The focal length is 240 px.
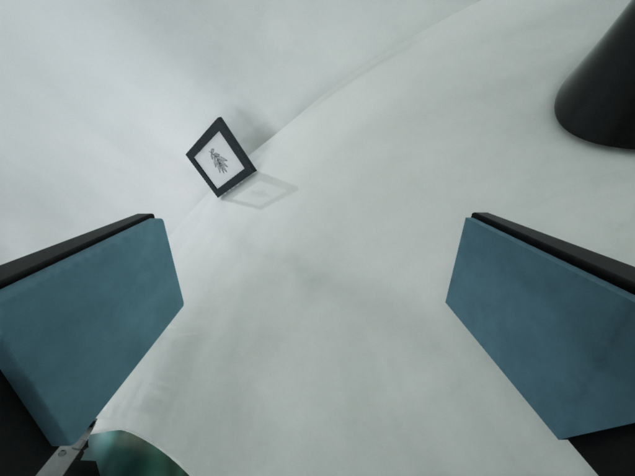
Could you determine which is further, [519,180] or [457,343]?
[519,180]

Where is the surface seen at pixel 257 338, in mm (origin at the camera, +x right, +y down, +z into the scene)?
(-54, 90, 216)

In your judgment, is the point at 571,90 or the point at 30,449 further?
the point at 571,90

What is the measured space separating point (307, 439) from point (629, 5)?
0.26m

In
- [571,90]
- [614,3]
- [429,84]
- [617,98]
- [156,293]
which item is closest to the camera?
[156,293]

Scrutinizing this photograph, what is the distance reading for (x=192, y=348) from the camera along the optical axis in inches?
11.32

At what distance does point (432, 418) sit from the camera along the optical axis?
107 mm

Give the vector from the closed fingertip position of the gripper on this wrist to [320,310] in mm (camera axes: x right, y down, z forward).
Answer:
(3, 47, 113)

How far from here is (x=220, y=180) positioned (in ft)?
1.83

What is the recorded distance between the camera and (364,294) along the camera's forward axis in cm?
16.5

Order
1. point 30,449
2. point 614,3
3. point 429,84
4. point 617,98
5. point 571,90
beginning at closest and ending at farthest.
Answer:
point 30,449 < point 617,98 < point 571,90 < point 614,3 < point 429,84

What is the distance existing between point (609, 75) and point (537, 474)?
6.54 inches

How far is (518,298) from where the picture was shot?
0.161ft

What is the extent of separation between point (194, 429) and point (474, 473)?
217 millimetres

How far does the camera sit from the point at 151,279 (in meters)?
0.06

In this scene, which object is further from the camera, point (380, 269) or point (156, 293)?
point (380, 269)

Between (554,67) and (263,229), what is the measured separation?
11.86 inches

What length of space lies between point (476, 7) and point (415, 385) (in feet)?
1.23

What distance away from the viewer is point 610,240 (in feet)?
0.32

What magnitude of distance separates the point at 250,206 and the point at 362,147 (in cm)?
22.4

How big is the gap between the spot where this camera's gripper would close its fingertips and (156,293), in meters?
0.04

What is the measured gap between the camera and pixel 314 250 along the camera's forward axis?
227 millimetres

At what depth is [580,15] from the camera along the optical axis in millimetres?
166

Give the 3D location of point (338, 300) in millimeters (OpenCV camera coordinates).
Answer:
(16, 46, 176)

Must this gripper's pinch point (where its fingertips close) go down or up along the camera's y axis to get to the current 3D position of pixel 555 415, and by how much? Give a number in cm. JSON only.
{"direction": "down", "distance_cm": 2.3}

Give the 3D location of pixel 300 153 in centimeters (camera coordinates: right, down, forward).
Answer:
(-2.7, -13.5, 38.7)

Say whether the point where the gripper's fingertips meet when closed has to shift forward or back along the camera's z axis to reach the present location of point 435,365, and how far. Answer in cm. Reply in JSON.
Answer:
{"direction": "forward", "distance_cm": 4.5}
